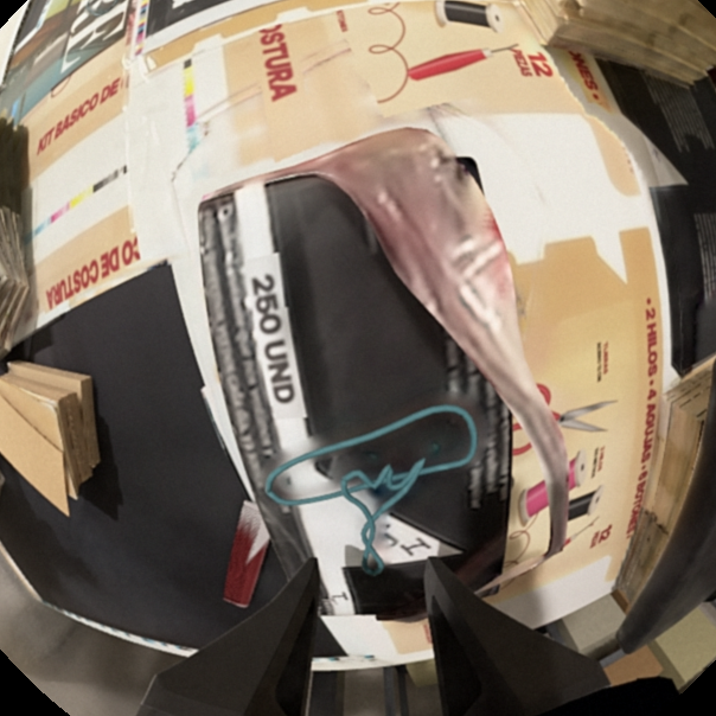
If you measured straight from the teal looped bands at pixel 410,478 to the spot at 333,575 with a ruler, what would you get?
~7.3 cm
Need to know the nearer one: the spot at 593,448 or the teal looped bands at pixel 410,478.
the teal looped bands at pixel 410,478
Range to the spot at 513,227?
~15.6 cm
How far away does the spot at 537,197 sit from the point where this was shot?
~15.2 cm
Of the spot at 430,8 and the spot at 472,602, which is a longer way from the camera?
the spot at 430,8
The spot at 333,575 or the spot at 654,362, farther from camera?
the spot at 654,362
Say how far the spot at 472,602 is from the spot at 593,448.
~17.9 cm
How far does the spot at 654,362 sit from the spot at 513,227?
~15.3 cm
